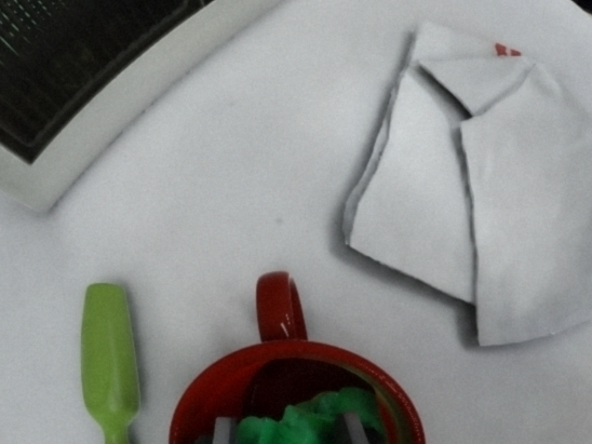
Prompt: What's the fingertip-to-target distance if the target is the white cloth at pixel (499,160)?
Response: 0.188 m

